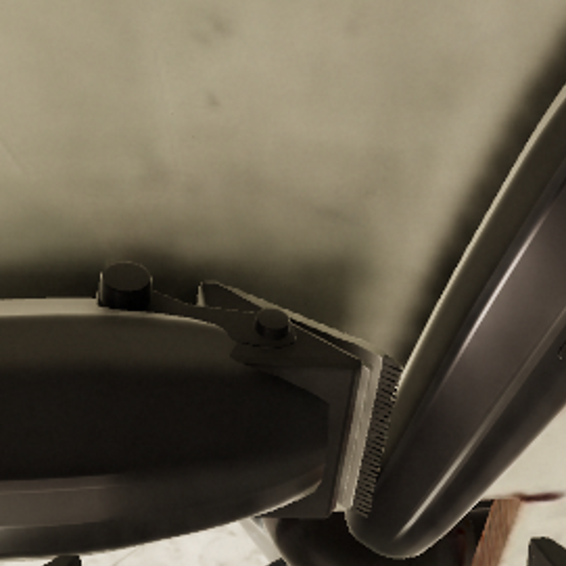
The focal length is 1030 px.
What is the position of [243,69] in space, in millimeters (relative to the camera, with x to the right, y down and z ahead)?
(-7, -39, 191)

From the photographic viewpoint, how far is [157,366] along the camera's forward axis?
0.186 m

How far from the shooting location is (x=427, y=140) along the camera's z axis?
8.15 inches

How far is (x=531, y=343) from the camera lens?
0.202 meters

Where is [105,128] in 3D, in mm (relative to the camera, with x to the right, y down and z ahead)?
(-32, -28, 192)

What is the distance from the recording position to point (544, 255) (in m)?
0.194

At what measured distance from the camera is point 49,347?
183 mm

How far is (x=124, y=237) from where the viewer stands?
20.6 cm

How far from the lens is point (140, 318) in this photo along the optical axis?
19.4 centimetres

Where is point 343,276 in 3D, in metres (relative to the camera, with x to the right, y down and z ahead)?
(0.013, -0.001, 0.222)

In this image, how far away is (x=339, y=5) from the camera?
18.7 cm

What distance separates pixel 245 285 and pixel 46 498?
6.3 cm

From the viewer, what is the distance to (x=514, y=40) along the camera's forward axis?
19.8cm

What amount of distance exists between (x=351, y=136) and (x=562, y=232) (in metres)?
0.045

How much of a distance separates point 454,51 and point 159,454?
0.307ft

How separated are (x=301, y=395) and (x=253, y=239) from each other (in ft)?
0.118
